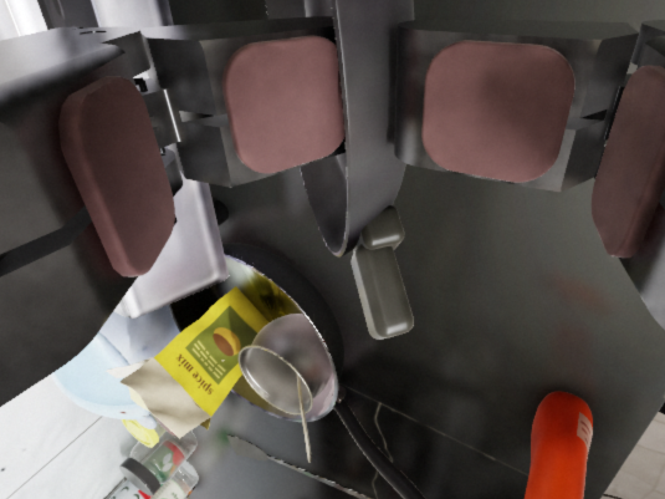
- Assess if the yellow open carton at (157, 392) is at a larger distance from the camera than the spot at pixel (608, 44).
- Yes
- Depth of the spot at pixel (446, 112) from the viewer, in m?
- 0.090 m
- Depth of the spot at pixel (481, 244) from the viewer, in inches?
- 12.6 in
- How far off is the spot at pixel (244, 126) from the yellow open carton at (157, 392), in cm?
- 41.6 cm
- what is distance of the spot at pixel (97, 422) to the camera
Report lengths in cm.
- 84.8 cm
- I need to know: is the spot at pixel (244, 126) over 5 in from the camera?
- No
